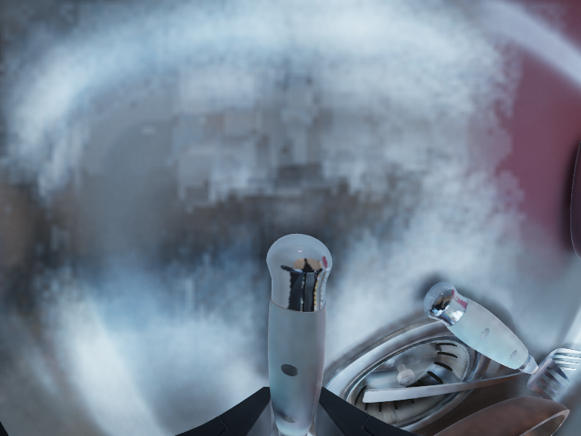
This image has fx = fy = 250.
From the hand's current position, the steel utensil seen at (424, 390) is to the right.
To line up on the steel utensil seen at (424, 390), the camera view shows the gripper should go down.
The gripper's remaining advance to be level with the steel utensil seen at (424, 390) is 2.6 centimetres.
